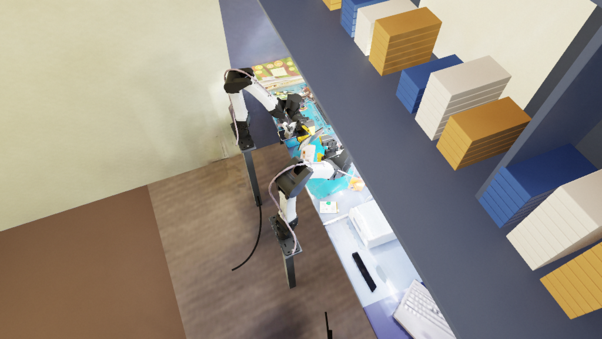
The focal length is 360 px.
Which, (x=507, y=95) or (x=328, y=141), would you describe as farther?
(x=328, y=141)

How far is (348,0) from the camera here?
47.93 inches

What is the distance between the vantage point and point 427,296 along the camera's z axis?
4.702 ft

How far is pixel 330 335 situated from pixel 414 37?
1.626 metres

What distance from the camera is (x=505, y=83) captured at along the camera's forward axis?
92.8 cm

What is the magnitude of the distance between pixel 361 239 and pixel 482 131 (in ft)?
2.731

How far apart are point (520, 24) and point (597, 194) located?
474 mm

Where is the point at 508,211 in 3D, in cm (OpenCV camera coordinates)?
(46.8, 9.5, 81.4)

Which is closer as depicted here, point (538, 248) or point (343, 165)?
point (538, 248)

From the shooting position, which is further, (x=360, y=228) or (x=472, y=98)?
(x=360, y=228)

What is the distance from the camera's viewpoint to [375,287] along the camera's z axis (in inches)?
57.92

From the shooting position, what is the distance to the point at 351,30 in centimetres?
126.6

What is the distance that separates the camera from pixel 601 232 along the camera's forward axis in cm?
71.4

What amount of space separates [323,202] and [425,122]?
2.588ft

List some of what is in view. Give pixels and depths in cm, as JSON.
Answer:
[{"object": "long black bar", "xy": [355, 257], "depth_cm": 154.0}]

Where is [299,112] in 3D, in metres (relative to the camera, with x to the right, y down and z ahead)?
(-0.007, -0.271, 1.729)

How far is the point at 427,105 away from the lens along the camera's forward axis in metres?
0.979

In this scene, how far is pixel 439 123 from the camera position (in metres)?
0.956
